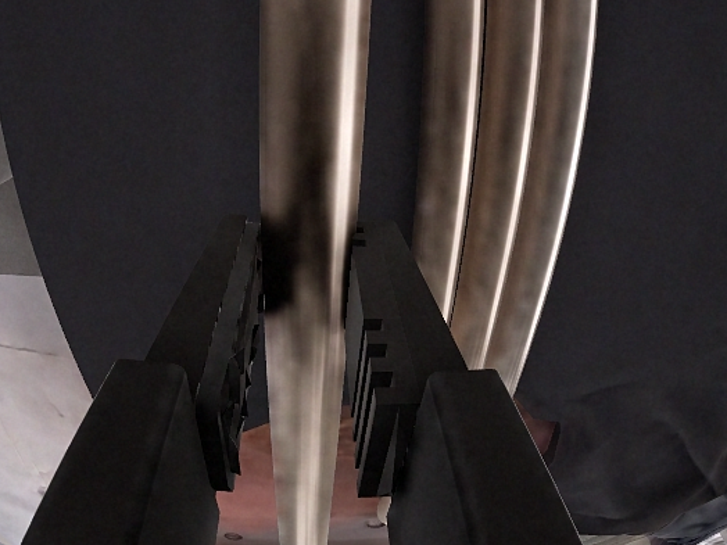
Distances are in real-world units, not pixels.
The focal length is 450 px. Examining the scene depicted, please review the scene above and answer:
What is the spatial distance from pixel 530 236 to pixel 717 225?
0.096 meters

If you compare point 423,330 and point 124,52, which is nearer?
point 423,330

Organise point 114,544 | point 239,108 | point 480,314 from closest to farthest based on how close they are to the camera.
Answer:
point 114,544 → point 239,108 → point 480,314

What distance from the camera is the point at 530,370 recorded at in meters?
0.163

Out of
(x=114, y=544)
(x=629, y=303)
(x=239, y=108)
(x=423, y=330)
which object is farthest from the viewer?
(x=629, y=303)

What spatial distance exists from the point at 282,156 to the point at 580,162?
0.334ft

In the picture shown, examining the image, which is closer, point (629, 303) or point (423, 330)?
point (423, 330)

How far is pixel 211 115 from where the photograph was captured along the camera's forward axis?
4.07 inches

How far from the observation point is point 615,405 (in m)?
0.180

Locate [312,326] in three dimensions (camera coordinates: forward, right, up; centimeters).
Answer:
(6.6, -0.7, -0.8)

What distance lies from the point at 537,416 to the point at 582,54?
0.478ft

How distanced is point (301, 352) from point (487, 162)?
6.8 centimetres

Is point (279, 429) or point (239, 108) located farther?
point (239, 108)

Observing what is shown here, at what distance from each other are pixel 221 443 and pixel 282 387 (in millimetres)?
37

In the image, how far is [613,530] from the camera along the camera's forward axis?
0.804 ft

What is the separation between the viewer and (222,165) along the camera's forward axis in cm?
11.1

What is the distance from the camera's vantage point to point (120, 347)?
0.139 meters

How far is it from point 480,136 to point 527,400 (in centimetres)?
11.5

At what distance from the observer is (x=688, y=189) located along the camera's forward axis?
0.129 metres

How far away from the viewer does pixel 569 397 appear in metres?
0.175

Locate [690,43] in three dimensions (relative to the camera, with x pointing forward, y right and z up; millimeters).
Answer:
(102, 104, 68)

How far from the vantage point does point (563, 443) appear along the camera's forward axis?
0.186m

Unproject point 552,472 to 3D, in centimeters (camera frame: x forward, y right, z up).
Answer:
(19.8, 9.6, -10.1)
